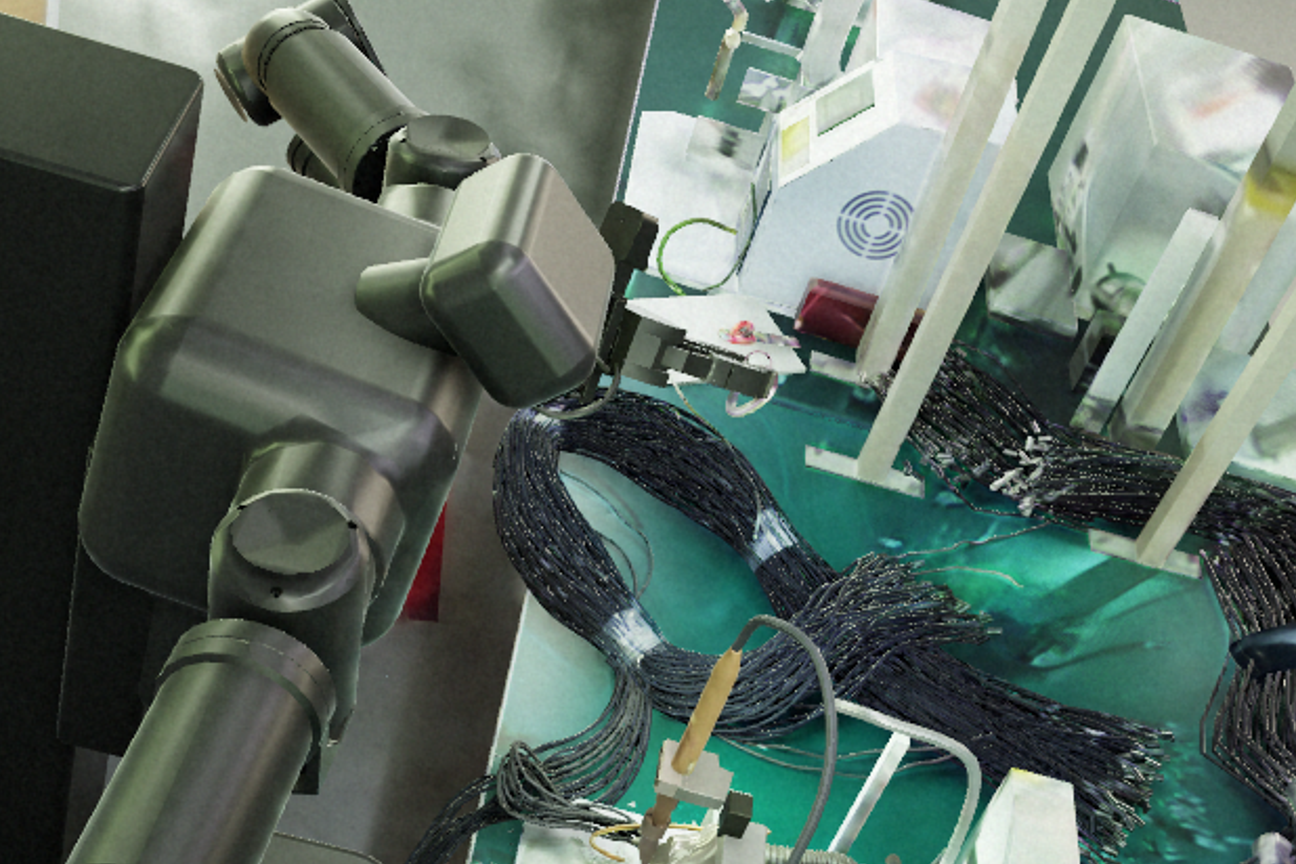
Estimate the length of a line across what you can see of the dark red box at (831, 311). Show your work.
Actual size ≈ 8.5 cm
Endpoints: (799, 302), (868, 322)
Apparent size = √((868 − 799)² + (322 − 302)²) = 72 px
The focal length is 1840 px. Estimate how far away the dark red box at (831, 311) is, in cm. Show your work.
Depth = focal length × actual size / apparent size = 1840 × 8.5 / 72 = 217.2 cm
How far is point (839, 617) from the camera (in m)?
1.70
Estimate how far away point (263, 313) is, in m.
1.13
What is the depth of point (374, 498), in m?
1.09
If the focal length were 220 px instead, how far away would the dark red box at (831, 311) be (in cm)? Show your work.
Depth = focal length × actual size / apparent size = 220 × 8.5 / 72 = 26.0 cm
